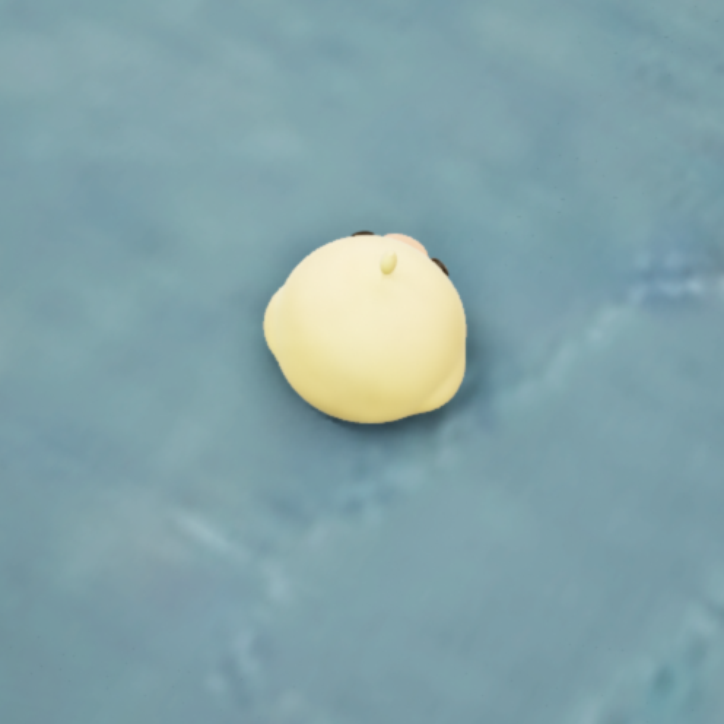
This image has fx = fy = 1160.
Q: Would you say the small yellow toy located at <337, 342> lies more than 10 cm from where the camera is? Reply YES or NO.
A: YES
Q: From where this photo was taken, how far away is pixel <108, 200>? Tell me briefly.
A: 22.5 cm, roughly.
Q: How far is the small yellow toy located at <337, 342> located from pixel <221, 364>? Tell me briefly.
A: It's about 3.3 cm.
